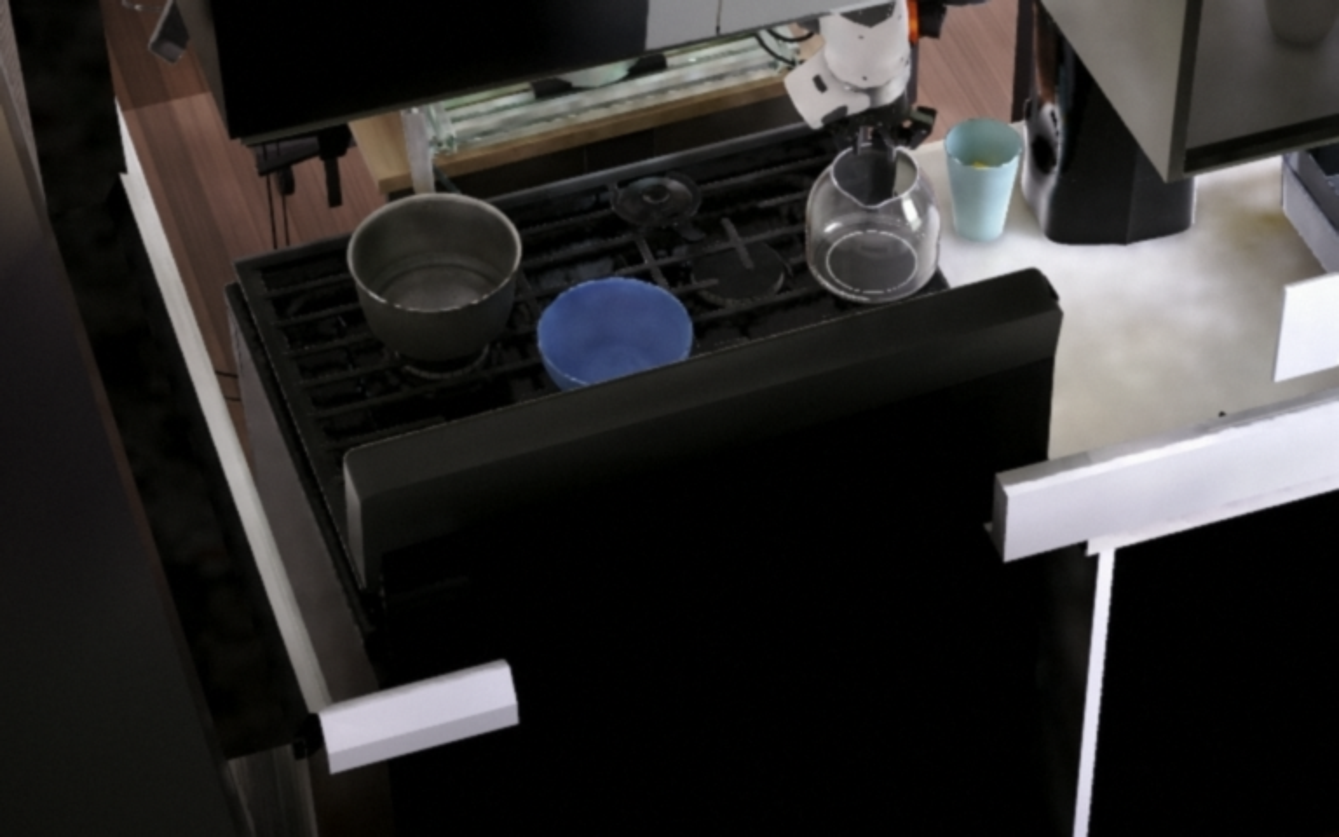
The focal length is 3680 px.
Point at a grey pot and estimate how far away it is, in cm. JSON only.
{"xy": [408, 285], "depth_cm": 414.7}
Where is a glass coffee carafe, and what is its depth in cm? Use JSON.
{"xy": [869, 244], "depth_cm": 405.3}
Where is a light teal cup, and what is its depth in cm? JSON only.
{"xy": [966, 143], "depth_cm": 421.7}
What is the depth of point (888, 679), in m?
4.106
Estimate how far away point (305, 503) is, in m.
4.002
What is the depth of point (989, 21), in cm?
596.5
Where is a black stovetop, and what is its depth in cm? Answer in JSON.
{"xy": [248, 276], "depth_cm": 416.9}
